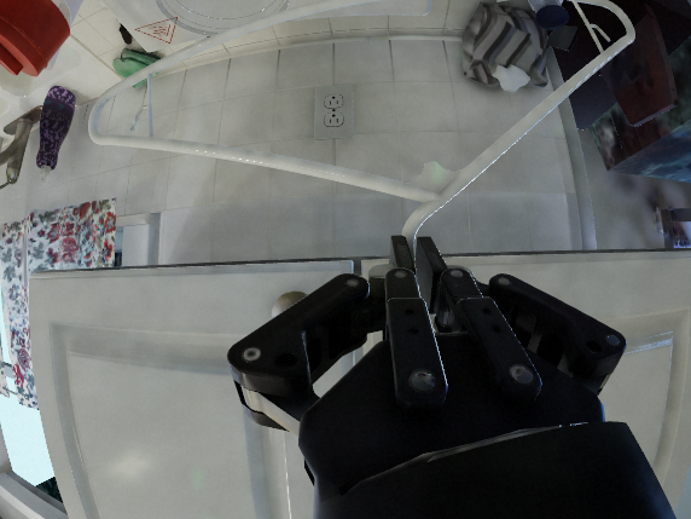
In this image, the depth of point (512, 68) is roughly 0.477 meters.
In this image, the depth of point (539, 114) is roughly 0.158 meters.
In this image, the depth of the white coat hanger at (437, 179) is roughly 0.164 meters.
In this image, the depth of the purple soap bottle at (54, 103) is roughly 0.551 meters.
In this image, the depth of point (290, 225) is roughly 0.563 meters.
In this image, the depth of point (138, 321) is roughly 0.250 meters.
